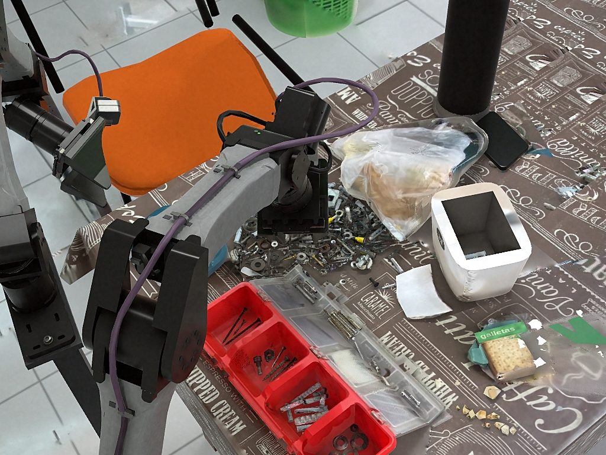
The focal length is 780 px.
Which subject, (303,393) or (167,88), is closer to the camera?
(303,393)

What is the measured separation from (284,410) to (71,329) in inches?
12.73

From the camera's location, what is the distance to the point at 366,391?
3.268 feet

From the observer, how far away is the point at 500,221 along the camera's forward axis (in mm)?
1108

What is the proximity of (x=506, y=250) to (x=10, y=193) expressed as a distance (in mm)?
686

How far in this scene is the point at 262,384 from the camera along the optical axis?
41.21 inches

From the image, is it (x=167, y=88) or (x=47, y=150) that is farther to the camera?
(x=167, y=88)

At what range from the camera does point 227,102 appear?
1865 mm

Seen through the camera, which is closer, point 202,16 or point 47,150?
point 47,150

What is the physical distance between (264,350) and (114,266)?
442 millimetres

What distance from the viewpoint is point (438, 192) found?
111.8cm

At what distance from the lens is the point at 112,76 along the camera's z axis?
1.941 m

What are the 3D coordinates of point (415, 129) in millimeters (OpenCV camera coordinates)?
(182, -158, 1254)

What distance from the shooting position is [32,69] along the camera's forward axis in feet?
4.028

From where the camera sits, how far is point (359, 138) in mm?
1241

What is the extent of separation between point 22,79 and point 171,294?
0.733 metres

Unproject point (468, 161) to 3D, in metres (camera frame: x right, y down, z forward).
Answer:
(0.257, -0.102, 1.205)
